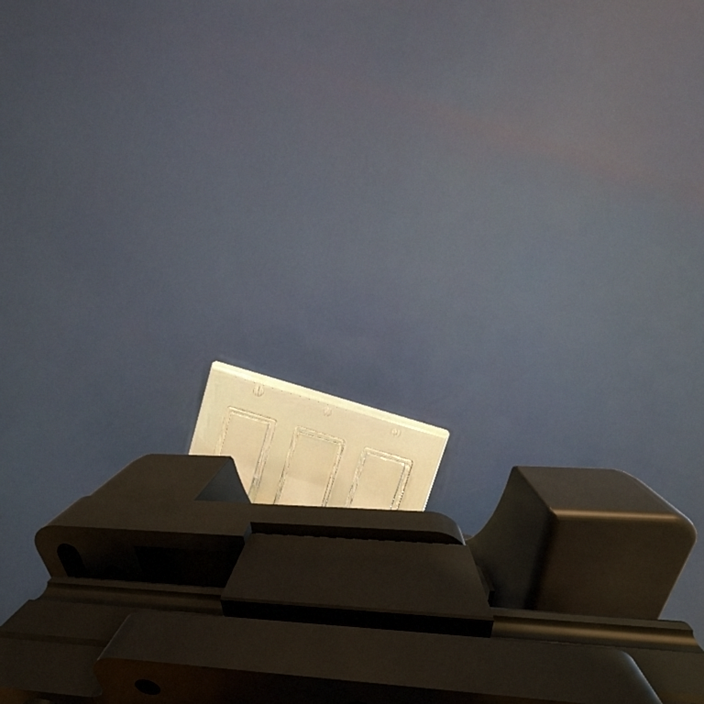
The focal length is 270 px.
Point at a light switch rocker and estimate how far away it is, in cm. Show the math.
Location: (382, 488)
Opposite edges: (358, 479), (395, 491)
Span in the image = sqrt((395 - 358)**2 + (491 - 479)**2) = 39 px
True span ~ 2.5 cm
Depth = focal length * true span / span in the image = 270 * 2.5 / 39 = 17.3 cm
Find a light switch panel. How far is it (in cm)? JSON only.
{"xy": [373, 424], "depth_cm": 17.1}
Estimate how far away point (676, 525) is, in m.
0.037
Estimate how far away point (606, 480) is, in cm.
4.3
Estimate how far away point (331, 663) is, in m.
0.023
